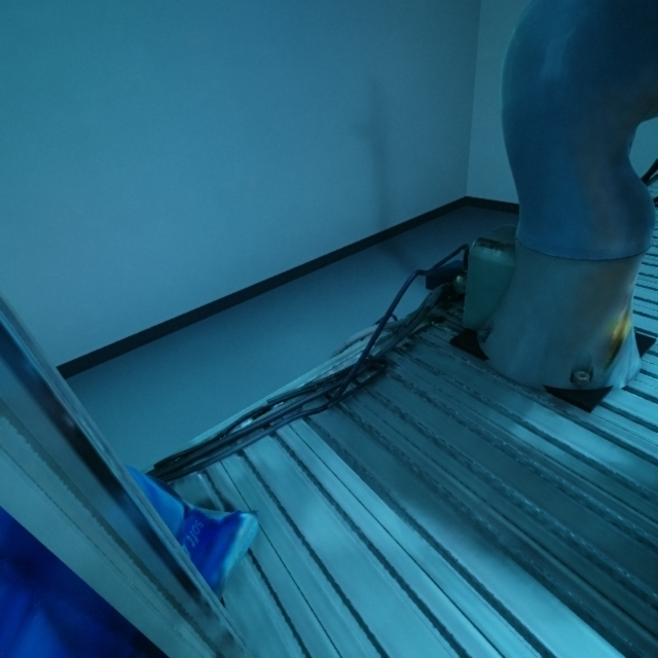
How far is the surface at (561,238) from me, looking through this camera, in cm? 39.1
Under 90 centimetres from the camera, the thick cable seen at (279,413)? Yes.
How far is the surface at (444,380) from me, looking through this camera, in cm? 51.3
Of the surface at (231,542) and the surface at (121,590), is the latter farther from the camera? No.
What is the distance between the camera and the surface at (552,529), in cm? 33.8
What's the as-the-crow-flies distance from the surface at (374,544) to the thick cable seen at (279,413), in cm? 19.3
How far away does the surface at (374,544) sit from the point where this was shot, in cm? 33.5
